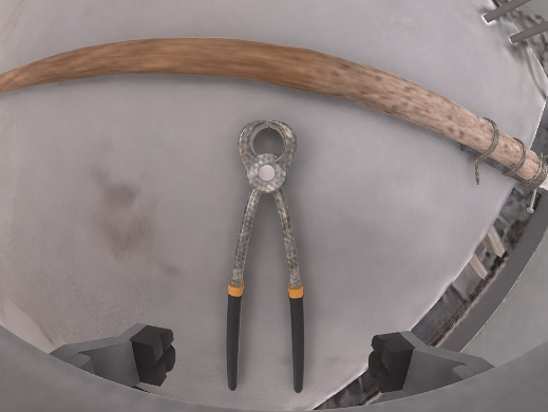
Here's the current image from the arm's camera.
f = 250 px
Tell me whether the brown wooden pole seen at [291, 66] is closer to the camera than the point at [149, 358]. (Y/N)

N

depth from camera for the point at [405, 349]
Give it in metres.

approximately 0.063 metres

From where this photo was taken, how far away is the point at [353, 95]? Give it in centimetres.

approximately 12.3 centimetres

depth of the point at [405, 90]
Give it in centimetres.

approximately 11.5 centimetres

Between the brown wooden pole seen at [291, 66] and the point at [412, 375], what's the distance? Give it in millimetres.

approximately 146 millimetres

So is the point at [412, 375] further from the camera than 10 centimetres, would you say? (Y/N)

N

